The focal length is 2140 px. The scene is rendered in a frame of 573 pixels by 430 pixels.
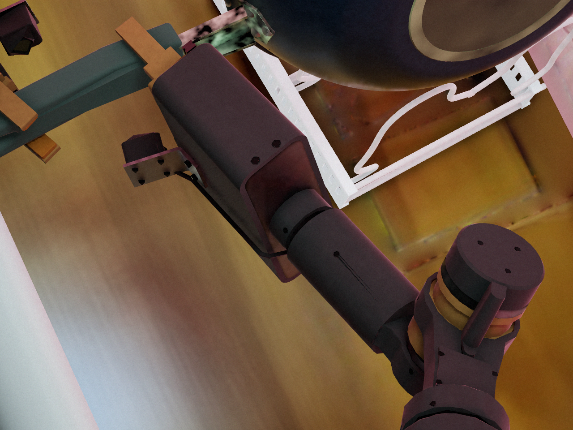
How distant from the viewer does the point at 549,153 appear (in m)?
1.650

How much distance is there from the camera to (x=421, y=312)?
3.780 feet

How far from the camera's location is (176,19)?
5.353 ft

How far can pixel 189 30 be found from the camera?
1294mm

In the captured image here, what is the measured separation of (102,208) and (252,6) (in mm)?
341

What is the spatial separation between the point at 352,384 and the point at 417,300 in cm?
42.6

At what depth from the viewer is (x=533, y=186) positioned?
5.385 feet

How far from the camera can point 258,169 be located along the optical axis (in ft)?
3.883

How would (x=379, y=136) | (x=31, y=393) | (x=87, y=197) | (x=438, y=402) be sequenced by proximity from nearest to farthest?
(x=31, y=393), (x=438, y=402), (x=379, y=136), (x=87, y=197)

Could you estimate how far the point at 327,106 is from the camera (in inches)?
64.26

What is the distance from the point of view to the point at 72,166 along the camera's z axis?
5.212 ft

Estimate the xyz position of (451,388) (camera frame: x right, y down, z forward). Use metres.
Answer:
(0.083, 0.087, 1.074)

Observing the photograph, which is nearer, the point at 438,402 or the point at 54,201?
the point at 438,402

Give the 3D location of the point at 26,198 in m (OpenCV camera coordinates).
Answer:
(-0.191, -0.012, 1.577)

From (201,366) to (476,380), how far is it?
0.483 m

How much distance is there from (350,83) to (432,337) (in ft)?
0.849
